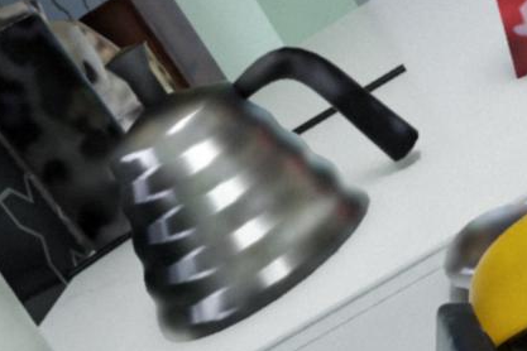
| the steel gooseneck kettle at (242,237) L-R distance from jaws | Left 7.7 cm |
| forward TCP travel left to the steel gooseneck kettle at (242,237) | 30.4 cm |
